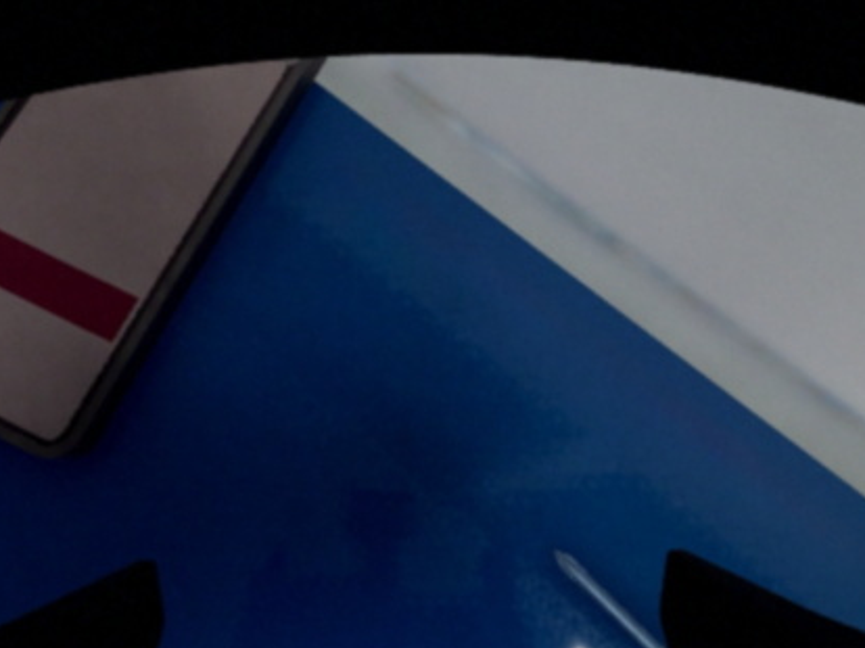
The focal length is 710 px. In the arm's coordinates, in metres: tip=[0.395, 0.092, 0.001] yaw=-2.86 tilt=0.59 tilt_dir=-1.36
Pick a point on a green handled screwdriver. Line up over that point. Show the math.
Green handled screwdriver: at (602, 596)
Spot straight below the gripper: (401, 561)
Offset right in the picture ≈ 0.058 m
Offset up in the picture ≈ -0.009 m
Picture right, in the arm's axes = (cos(yaw), sin(yaw)) = (cos(-2.86), sin(-2.86)) = (-0.961, -0.278)
Picture up, in the arm's axes = (-sin(yaw), cos(yaw)) = (0.278, -0.961)
Move = offset right × picture right + offset up × picture up = 0.058 × (-0.961, -0.278) + (-0.009) × (0.278, -0.961) = (-0.058, -0.007) m
New position = tip + move = (0.395, 0.092) + (-0.058, -0.007) = (0.337, 0.085) m
Distance to move = √((-0.058)² + (-0.007)²) = 0.058 m
Lined up already (within 0.02 m)? 0.058 ≥ 0.02, so no
